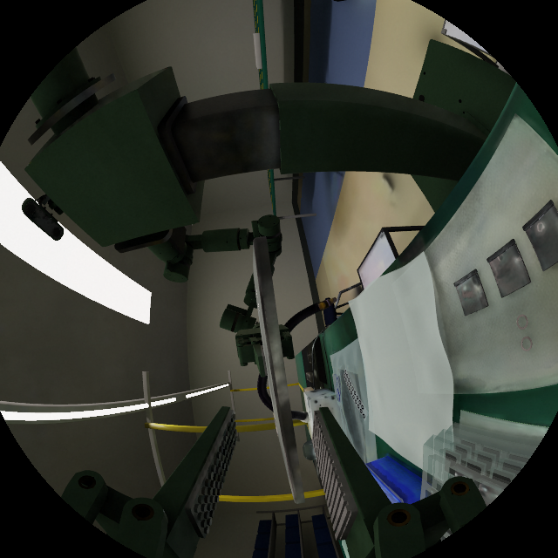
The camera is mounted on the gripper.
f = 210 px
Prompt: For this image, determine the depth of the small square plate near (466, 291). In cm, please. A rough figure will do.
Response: About 11 centimetres from the camera.

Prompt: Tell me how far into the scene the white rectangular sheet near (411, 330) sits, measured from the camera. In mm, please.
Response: Approximately 190 millimetres.

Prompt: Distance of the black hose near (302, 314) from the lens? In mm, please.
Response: I'd say 647 millimetres.

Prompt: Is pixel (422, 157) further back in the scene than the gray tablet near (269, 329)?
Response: yes

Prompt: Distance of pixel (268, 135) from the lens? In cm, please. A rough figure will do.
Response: The depth is 28 centimetres.

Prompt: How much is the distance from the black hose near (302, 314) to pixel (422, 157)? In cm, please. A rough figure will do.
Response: It comes to 53 centimetres.

